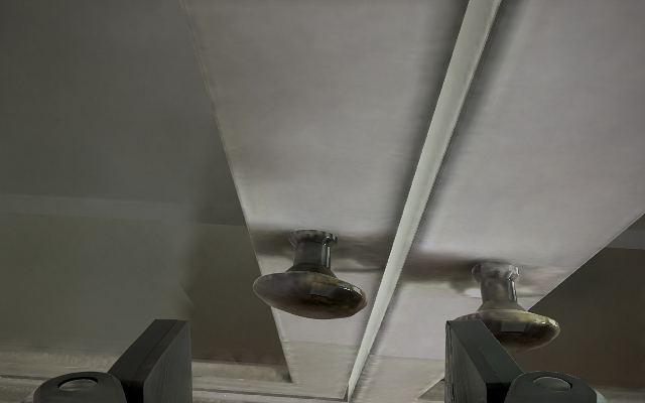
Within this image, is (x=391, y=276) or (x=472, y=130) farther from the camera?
(x=391, y=276)

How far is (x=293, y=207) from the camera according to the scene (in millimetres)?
196

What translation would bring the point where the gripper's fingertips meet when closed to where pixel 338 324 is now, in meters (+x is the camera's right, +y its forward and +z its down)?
(0.009, 0.195, 0.027)

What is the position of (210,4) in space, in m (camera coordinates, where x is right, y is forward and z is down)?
(-0.018, 0.113, -0.032)

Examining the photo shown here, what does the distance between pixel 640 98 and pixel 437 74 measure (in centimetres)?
3.6

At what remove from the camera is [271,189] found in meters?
0.185

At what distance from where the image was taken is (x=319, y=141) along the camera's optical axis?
0.514ft

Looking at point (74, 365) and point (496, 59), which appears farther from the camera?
point (74, 365)

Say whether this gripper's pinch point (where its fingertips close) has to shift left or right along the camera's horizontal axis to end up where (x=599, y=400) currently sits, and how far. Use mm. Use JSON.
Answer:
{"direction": "right", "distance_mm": 44}

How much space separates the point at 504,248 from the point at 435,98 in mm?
80

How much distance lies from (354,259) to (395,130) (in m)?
0.097

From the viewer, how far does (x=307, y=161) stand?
16.7 cm

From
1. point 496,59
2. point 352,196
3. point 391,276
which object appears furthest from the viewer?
point 391,276

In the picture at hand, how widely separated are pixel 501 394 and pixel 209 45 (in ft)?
0.253

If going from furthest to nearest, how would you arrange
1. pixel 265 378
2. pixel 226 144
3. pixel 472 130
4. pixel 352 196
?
1. pixel 265 378
2. pixel 352 196
3. pixel 226 144
4. pixel 472 130

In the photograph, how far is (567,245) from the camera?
19.6 centimetres

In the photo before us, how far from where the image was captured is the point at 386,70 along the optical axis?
0.418 feet

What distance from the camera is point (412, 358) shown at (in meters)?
0.388

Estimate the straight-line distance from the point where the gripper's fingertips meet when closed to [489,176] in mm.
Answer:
57

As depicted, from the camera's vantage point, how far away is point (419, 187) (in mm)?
191

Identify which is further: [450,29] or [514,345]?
[514,345]

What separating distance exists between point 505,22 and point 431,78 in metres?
0.026

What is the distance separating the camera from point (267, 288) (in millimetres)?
204

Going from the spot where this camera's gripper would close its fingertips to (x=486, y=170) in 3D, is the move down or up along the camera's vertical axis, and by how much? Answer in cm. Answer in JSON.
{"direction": "up", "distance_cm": 4.1}

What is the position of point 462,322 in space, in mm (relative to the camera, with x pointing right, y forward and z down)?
(28, 139, 25)

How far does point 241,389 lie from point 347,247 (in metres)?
0.465

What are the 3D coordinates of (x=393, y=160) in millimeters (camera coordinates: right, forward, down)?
(17, 164, -10)
